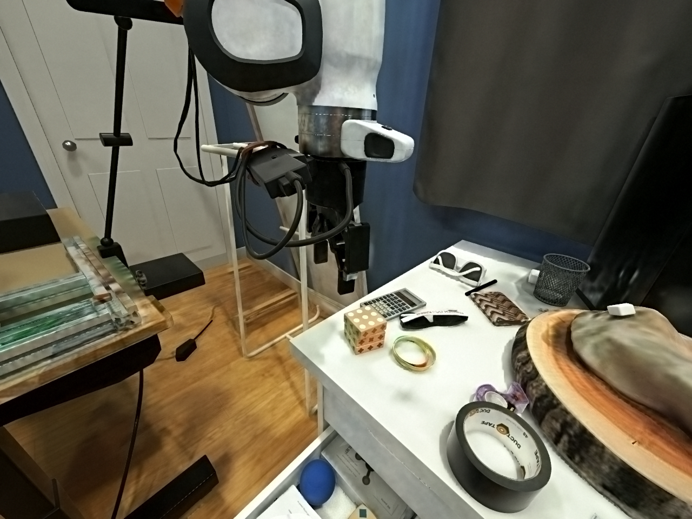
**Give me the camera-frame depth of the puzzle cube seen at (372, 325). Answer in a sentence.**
The puzzle cube seen at (372, 325) is at a depth of 46.2 centimetres.

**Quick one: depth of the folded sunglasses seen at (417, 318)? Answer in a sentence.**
The folded sunglasses seen at (417, 318) have a depth from the camera of 56.5 centimetres.

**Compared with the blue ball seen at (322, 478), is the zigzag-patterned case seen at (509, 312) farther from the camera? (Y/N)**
Y

